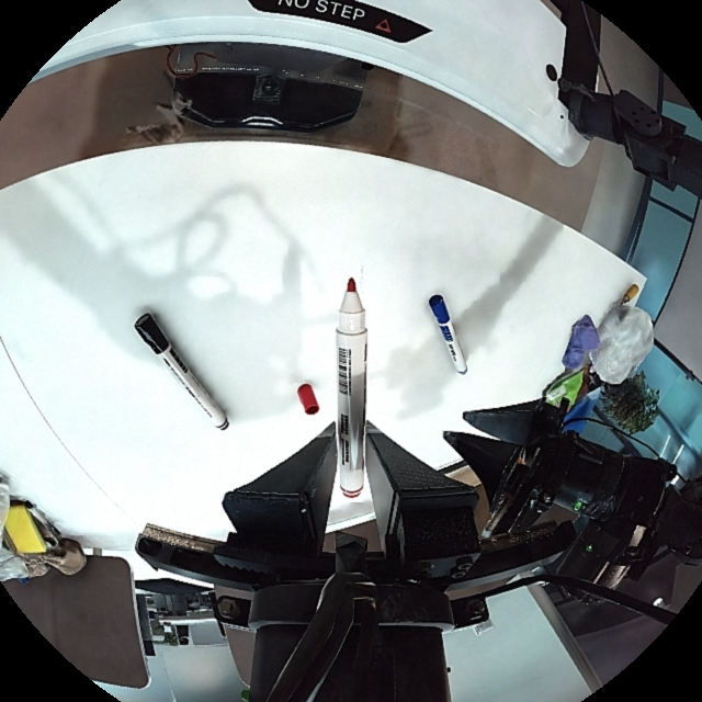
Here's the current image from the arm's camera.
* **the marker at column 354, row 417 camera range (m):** 0.142
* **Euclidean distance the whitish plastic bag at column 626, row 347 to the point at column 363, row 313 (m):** 0.729
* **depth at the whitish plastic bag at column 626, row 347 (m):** 0.462
